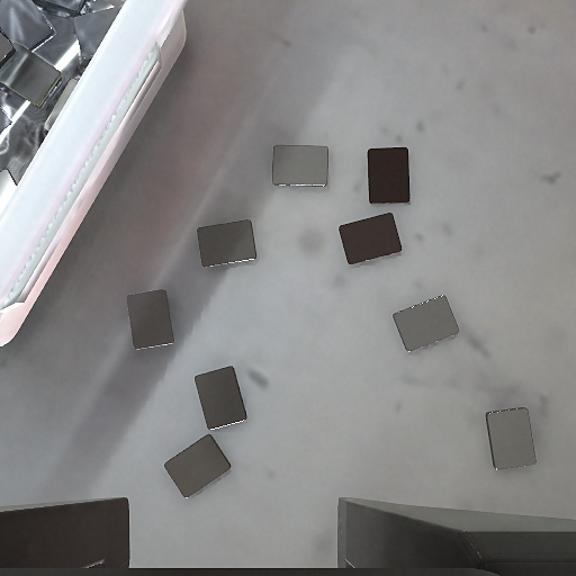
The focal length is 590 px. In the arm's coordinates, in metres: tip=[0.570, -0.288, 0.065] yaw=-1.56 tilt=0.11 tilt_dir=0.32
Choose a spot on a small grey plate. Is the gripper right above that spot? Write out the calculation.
Small grey plate: pixel (288, 163)
Going straight down, the gripper lands at: (264, 442)
Gap right in the picture ≈ 0.008 m
Gap up in the picture ≈ 0.093 m
Picture right, in the arm's axes = (cos(yaw), sin(yaw)) = (cos(-1.56), sin(-1.56)) = (0.011, -1.000)
Picture up, in the arm's axes = (-sin(yaw), cos(yaw)) = (1.000, 0.011)
Move = gap right × picture right + gap up × picture up = 0.008 × (0.011, -1.000) + 0.093 × (1.000, 0.011) = (0.093, -0.007) m
New position = tip + move = (0.570, -0.288) + (0.093, -0.007) = (0.663, -0.295) m
Distance to move = √(0.093² + (-0.007)²) = 0.093 m
Lined up (within 0.02 m)? 0.093 ≥ 0.02, so no
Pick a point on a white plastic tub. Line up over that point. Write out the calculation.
White plastic tub: pixel (54, 203)
Going straight down, the gripper lands at: (264, 442)
Gap right in the picture ≈ -0.045 m
Gap up in the picture ≈ 0.069 m
Picture right, in the arm's axes = (cos(yaw), sin(yaw)) = (cos(-1.56), sin(-1.56)) = (0.011, -1.000)
Picture up, in the arm's axes = (-sin(yaw), cos(yaw)) = (1.000, 0.011)
Move = gap right × picture right + gap up × picture up = -0.045 × (0.011, -1.000) + 0.069 × (1.000, 0.011) = (0.069, 0.046) m
New position = tip + move = (0.570, -0.288) + (0.069, 0.046) = (0.639, -0.242) m
Distance to move = √(0.069² + 0.046²) = 0.083 m
Already lined up (within 0.02 m)? 0.083 ≥ 0.02, so no
